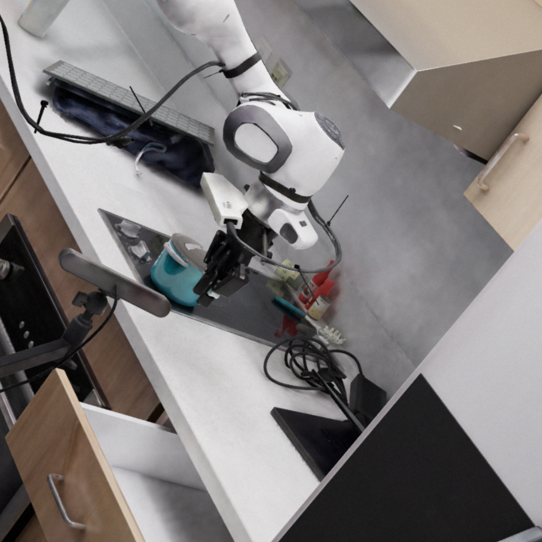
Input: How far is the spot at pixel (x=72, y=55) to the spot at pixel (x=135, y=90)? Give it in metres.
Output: about 0.18 metres
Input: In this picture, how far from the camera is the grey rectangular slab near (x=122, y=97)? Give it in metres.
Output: about 3.27 metres
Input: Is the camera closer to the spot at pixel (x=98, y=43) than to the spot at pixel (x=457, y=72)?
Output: no
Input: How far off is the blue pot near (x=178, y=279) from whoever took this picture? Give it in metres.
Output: about 2.63 metres
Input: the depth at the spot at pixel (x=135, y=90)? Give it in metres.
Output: about 3.61 metres
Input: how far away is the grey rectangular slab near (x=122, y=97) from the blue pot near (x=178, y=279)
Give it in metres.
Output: about 0.78 metres
